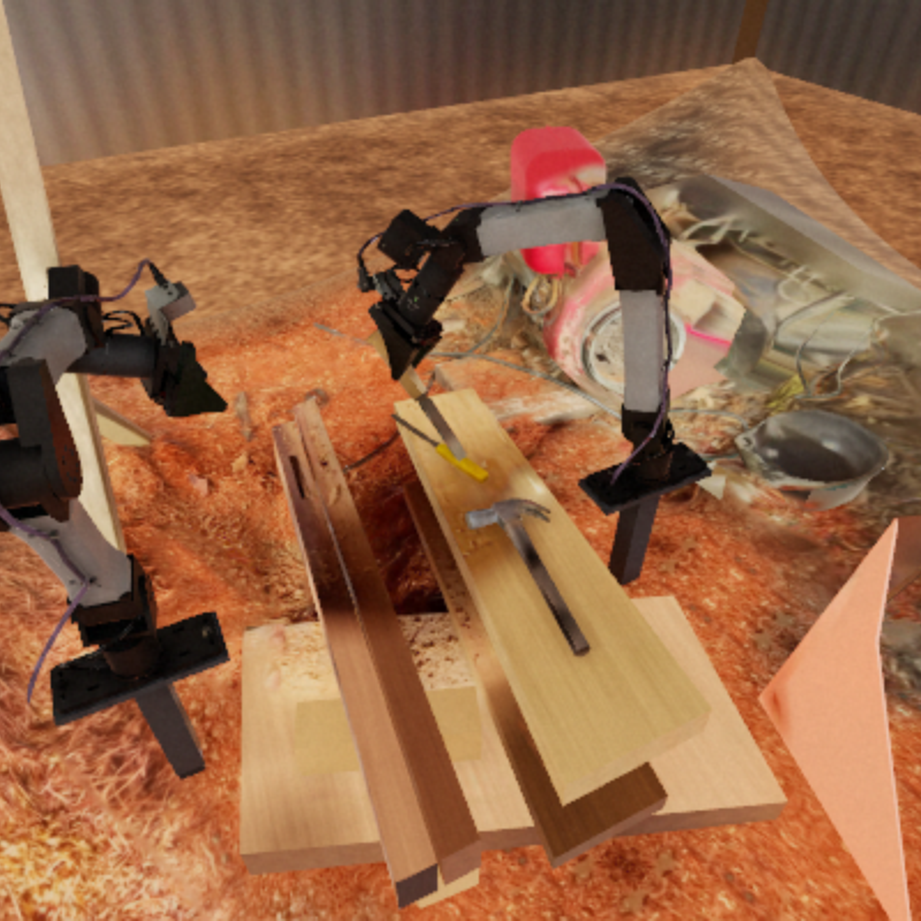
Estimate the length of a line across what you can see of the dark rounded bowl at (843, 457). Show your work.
Physical size ≈ 23.9 cm
Opposite edges: (773, 415), (855, 497)
Size in the image = sqrt((855 - 773)^2 + (497 - 415)^2) = 116 px
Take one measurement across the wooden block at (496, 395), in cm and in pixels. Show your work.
Physical size ≈ 34.7 cm
Opposite edges: (435, 375), (566, 419)
Size in the image = sqrt((566 - 435)^2 + (419 - 375)^2) = 138 px
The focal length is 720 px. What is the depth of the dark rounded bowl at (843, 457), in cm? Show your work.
Distance from the camera = focal length * physical size / size in the image = 720 * 23.9 / 116 = 148.3 cm
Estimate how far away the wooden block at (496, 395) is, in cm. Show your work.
Distance from the camera = focal length * physical size / size in the image = 720 * 34.7 / 138 = 181.0 cm
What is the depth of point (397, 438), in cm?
167.5
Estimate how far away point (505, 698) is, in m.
1.057
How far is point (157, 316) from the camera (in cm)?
88.5
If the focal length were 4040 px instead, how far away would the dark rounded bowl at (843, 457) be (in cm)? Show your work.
Distance from the camera = focal length * physical size / size in the image = 4040 * 23.9 / 116 = 832.4 cm
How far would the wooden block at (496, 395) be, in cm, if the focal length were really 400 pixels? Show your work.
Distance from the camera = focal length * physical size / size in the image = 400 * 34.7 / 138 = 100.6 cm
